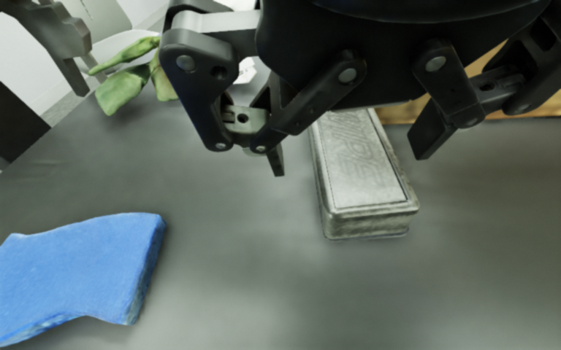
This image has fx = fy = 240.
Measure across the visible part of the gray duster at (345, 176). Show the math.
True size ≈ 5.2 cm
Opposite edges: (315, 181), (402, 167)
Size in the image = √((402 - 315)² + (181 - 167)²) = 88 px
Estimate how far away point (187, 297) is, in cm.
14.1
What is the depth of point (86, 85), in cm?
42.8
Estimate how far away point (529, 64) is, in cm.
10.2
